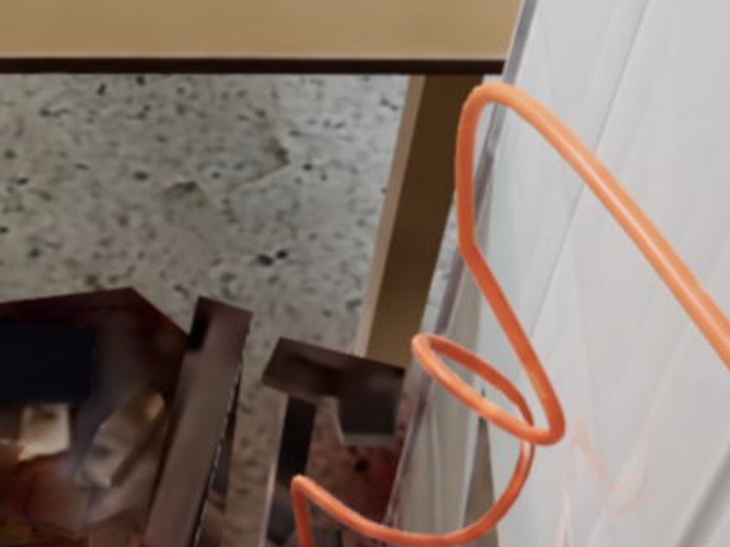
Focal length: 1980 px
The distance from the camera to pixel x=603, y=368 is 1.19 m.
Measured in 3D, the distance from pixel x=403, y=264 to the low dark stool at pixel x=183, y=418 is 0.57 m.
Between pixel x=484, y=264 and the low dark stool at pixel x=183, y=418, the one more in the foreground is pixel x=484, y=264.
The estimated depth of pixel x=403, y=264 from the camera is 2.25 m.
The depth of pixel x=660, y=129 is 1.07 m.
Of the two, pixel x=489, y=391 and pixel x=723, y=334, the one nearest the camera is pixel x=723, y=334.
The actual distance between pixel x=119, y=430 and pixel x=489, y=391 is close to 0.40 m.
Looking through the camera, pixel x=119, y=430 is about 1.79 m away.
